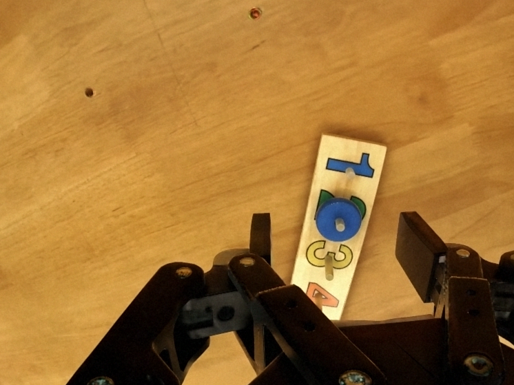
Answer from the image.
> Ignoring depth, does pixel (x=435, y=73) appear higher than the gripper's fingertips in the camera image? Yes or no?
yes
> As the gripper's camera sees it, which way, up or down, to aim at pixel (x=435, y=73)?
up
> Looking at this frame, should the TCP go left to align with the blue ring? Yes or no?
no
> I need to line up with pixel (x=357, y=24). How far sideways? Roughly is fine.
right 4cm
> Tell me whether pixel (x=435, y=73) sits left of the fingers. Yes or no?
no
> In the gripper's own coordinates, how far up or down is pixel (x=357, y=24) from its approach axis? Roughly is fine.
up 10cm
